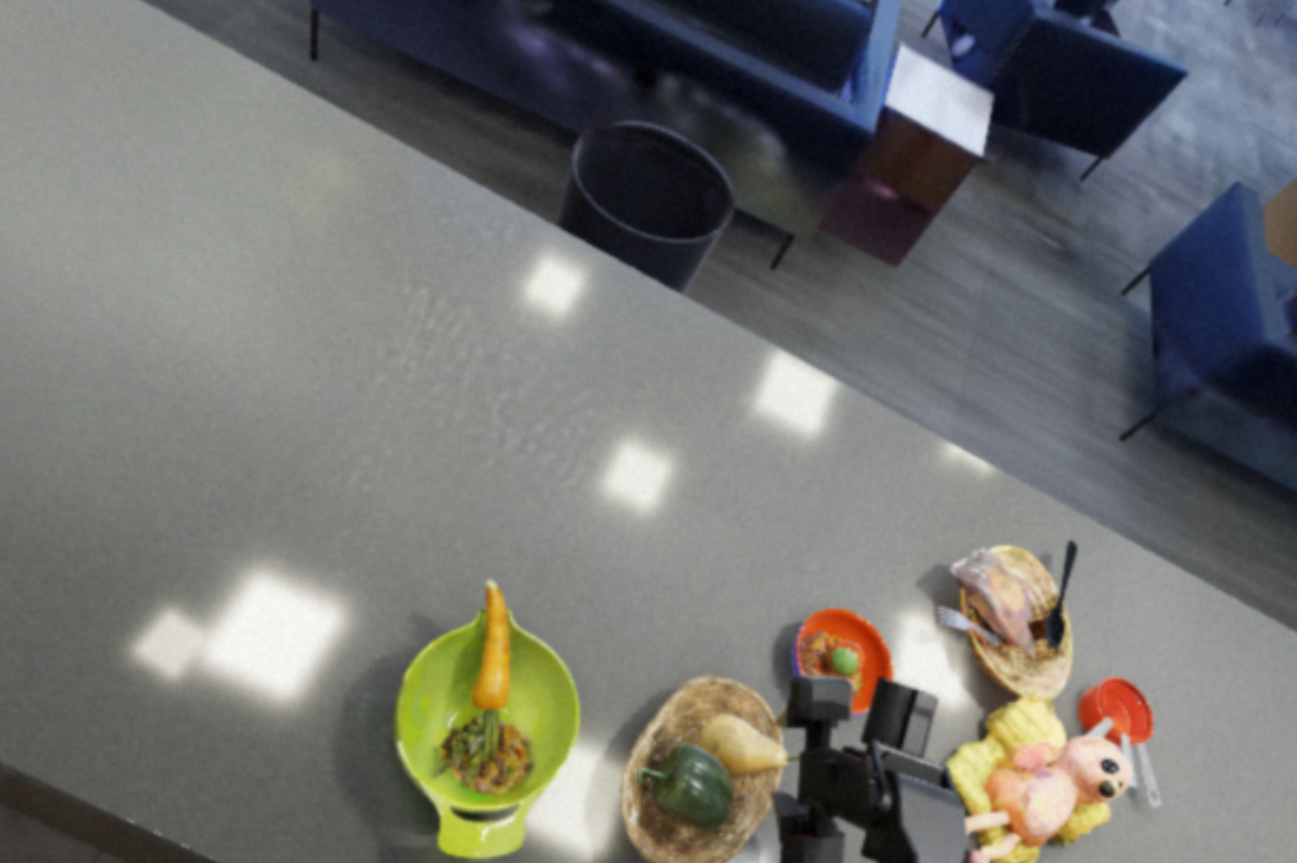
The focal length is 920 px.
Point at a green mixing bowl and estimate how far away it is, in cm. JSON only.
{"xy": [458, 665], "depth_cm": 100.5}
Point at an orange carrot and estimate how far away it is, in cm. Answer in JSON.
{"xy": [496, 660], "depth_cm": 96.7}
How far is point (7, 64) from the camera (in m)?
1.25
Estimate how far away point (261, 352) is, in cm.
115.6
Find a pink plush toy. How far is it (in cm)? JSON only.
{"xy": [1061, 787], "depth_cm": 110.4}
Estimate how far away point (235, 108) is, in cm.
135.3
